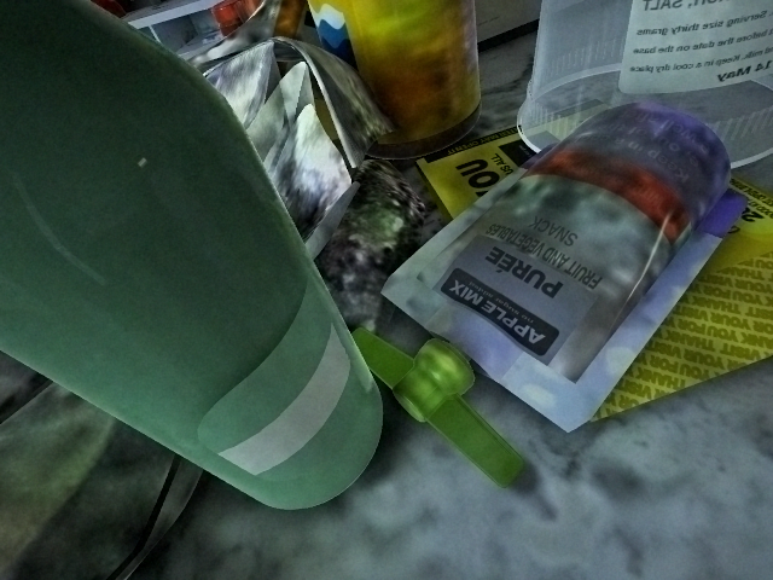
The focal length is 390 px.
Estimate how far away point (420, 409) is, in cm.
10.5
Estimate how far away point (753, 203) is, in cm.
13.9
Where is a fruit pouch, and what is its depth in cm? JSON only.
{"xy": [597, 232], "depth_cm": 11.9}
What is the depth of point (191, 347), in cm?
5.5
